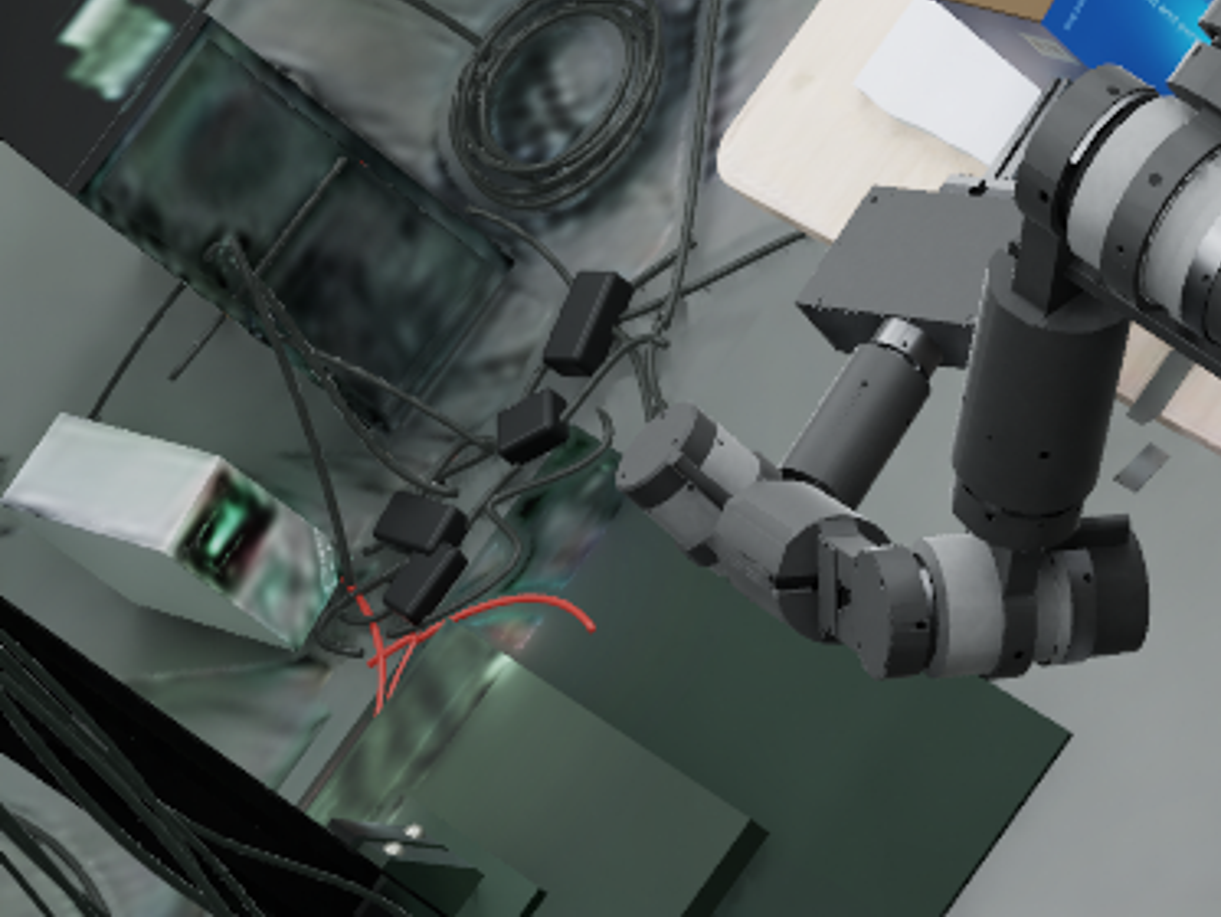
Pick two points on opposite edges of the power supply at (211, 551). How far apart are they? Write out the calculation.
Physical size ≈ 23.7 cm
Edge pixels: (43, 440), (315, 621)
Size in the image = √((315 − 43)² + (621 − 440)²) = 327 px
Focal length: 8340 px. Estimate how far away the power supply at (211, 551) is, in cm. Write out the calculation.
Distance = focal length × physical size ÷ size in the image = 8340 × 23.7 ÷ 327 = 604.5 cm
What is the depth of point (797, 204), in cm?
475.1
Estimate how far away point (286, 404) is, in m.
5.997
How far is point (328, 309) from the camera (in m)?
5.845
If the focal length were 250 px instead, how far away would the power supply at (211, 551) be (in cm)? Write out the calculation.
Distance = focal length × physical size ÷ size in the image = 250 × 23.7 ÷ 327 = 18.1 cm
